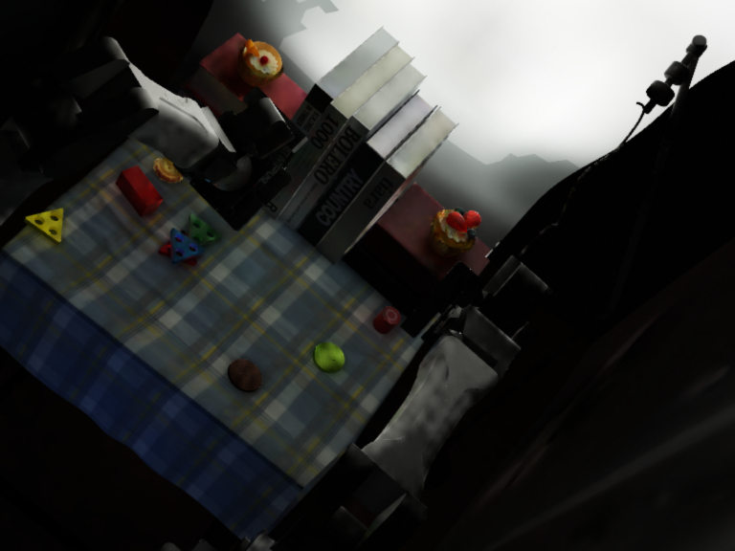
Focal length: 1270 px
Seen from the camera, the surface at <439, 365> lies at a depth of 118 centimeters.
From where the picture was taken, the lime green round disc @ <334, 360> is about 169 centimeters away.
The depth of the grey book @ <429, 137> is 170 centimeters.
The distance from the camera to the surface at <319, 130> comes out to 164 centimeters.
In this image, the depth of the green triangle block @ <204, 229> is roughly 171 centimeters.
